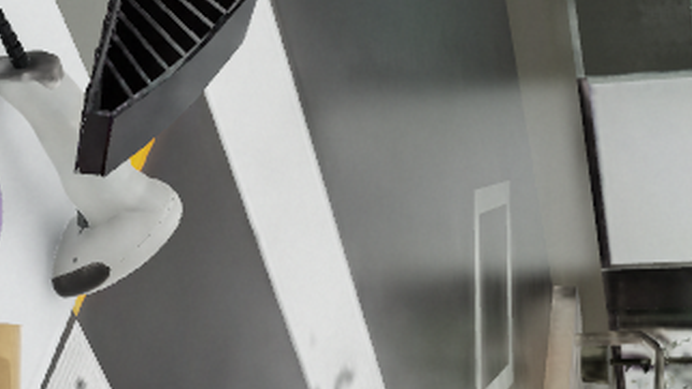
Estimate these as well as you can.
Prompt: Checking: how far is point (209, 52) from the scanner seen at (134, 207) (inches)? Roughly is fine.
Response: about 23 inches

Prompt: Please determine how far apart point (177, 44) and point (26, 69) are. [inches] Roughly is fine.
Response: about 22 inches

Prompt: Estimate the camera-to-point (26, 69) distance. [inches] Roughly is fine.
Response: about 31 inches

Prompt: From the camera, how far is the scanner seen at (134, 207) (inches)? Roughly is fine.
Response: about 32 inches

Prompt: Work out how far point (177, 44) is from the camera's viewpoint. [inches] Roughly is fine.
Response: about 10 inches

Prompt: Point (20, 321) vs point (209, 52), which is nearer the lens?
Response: point (209, 52)

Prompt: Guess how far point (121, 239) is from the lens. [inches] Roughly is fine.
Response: about 32 inches

